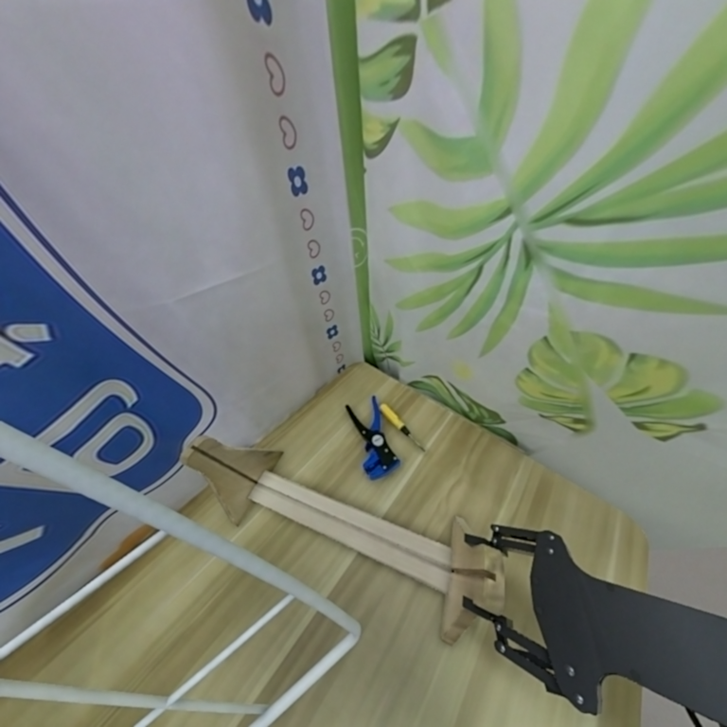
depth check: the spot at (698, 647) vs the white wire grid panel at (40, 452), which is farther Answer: spot at (698, 647)
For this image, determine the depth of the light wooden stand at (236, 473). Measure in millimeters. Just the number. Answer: 342
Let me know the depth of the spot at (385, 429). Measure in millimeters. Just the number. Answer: 461
